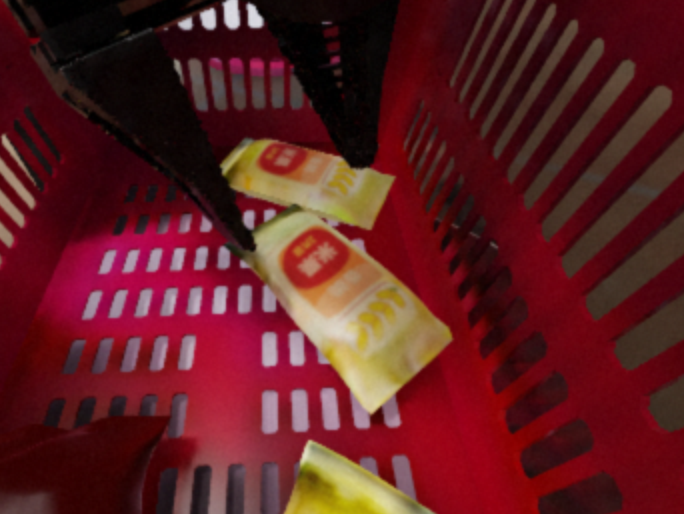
How far away does the yellow snack packet at x=395, y=343 sit from the point where this was shot?
15.6 cm.
Depth to pixel x=531, y=249, please.
12.9 cm.
Along the viewing direction, how far away is pixel x=547, y=391?
18.2 cm.
Compute the depth of pixel x=609, y=249 in camera coordinates.
10.4 cm.
